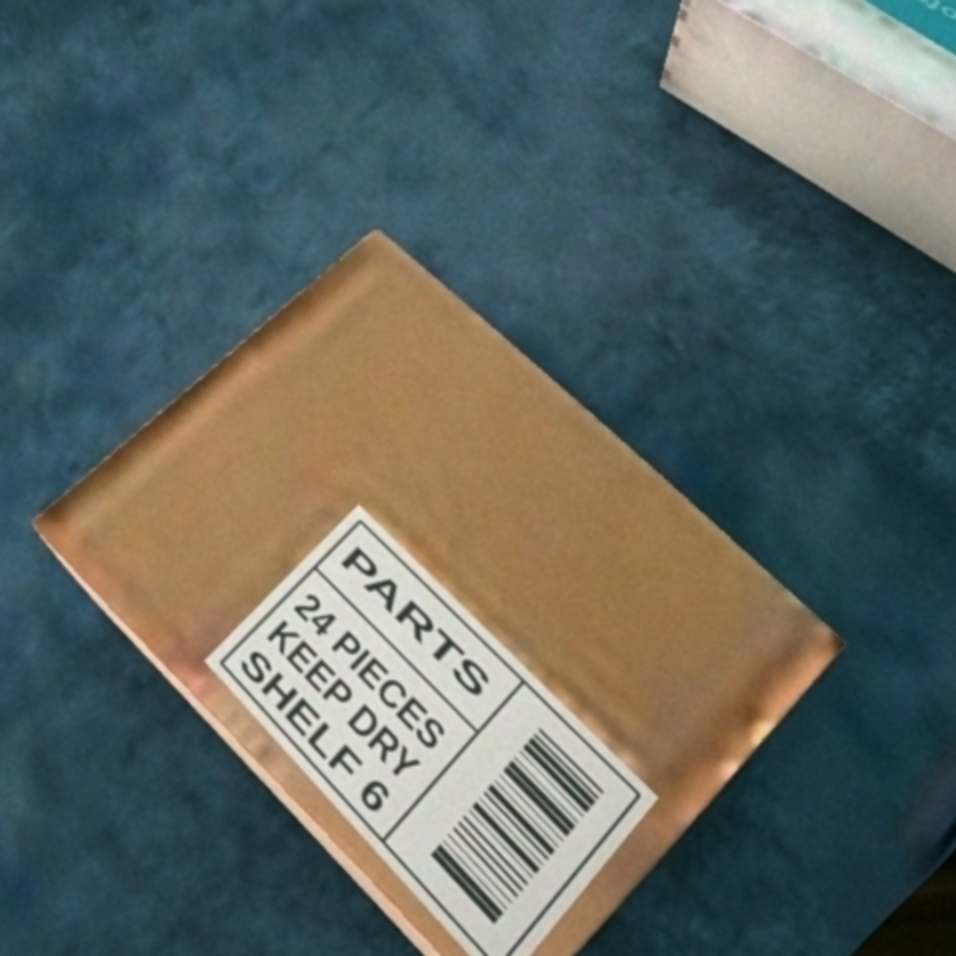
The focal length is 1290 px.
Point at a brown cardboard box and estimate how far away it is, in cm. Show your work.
Position in the image: (363, 577)
Opposite edges: (184, 392), (678, 837)
Size in pixels = sqrt((678 - 184)**2 + (837 - 392)**2) = 665 px
Physical size ~ 12.1 cm
Depth = focal length * physical size / size in pixels = 1290 * 12.1 / 665 = 23.5 cm
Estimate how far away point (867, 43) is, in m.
0.300
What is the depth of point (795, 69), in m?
0.307
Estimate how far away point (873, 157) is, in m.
0.311
